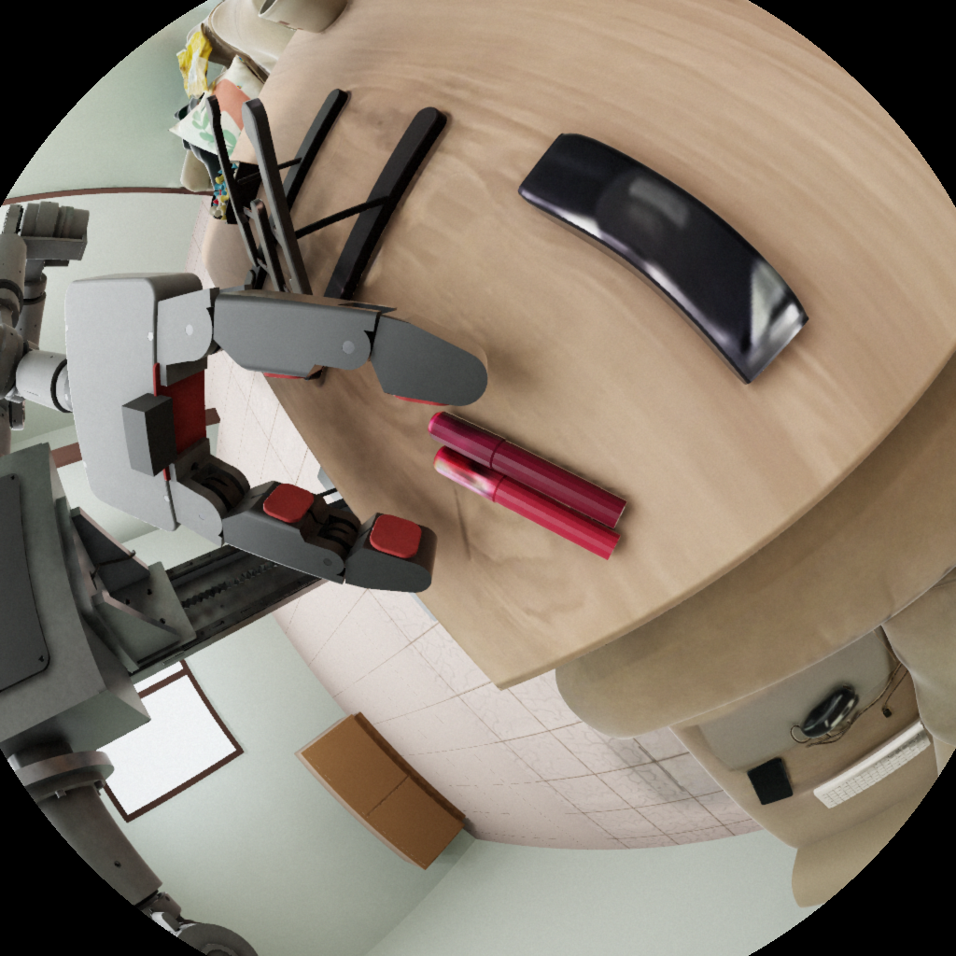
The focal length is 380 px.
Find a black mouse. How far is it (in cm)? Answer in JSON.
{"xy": [813, 724], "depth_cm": 36.4}
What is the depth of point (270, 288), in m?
0.346
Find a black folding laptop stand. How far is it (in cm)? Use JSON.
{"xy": [398, 176], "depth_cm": 20.8}
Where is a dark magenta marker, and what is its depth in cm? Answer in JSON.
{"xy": [541, 481], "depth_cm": 20.9}
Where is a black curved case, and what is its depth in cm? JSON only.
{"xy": [601, 201], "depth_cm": 13.4}
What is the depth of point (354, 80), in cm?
20.9
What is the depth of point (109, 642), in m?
0.246
